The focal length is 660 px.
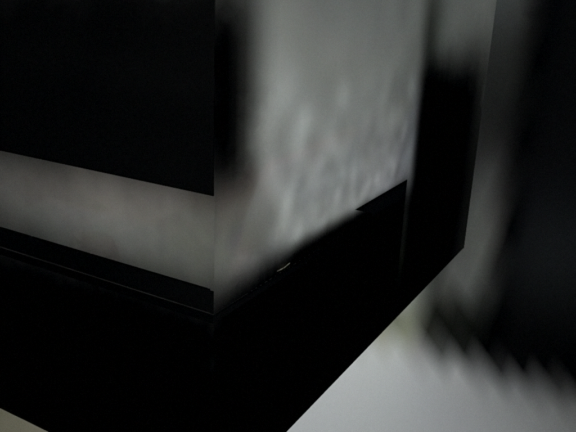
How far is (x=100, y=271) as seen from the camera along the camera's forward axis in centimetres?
277.3

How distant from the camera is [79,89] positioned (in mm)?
2563

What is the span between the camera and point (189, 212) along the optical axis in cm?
244.2

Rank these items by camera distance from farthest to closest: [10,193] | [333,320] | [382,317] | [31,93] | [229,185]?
1. [382,317]
2. [333,320]
3. [10,193]
4. [31,93]
5. [229,185]

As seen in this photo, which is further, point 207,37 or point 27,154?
point 27,154

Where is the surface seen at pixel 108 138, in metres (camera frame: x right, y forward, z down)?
(-0.697, 2.548, -0.303)

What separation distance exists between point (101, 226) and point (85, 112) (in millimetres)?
471

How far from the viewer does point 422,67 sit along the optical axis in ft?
13.35

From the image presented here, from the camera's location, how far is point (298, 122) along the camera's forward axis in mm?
2809

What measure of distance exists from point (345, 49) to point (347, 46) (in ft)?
0.07

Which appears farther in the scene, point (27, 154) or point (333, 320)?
point (333, 320)

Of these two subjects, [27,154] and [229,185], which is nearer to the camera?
[229,185]

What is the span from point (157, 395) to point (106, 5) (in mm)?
1583

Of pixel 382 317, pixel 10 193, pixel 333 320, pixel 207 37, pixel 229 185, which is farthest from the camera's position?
pixel 382 317

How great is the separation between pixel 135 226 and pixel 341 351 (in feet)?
5.45

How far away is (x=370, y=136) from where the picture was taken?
139.33 inches

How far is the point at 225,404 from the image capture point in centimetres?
271.9

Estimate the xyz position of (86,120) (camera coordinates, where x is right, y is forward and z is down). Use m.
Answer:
(-0.793, 2.584, -0.378)

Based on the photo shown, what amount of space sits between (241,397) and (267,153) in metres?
1.06

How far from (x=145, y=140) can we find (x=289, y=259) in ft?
2.93

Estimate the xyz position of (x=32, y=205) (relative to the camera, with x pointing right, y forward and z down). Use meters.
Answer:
(-1.125, 2.888, -0.048)

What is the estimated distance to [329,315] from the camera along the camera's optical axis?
3.52m

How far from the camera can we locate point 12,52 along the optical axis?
2.70 meters
